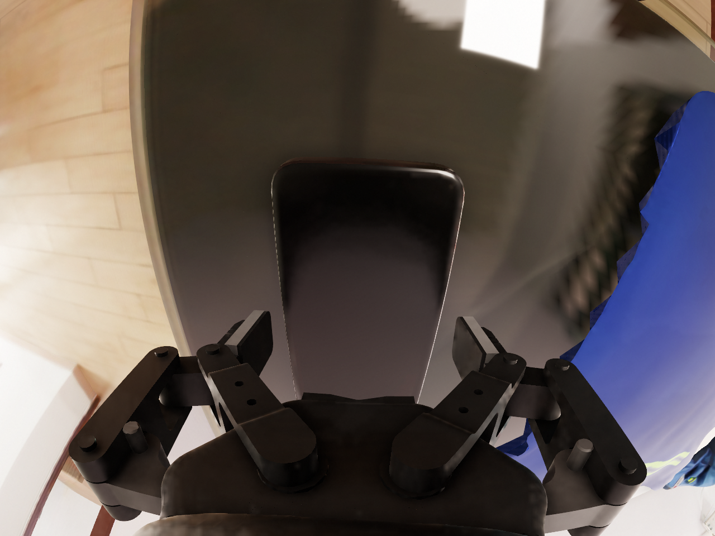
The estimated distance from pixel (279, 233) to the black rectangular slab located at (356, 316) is 5.4 cm.
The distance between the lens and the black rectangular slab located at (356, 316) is 15.4 cm.
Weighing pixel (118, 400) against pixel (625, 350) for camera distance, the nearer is pixel (118, 400).
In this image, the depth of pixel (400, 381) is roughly 17.8 cm.
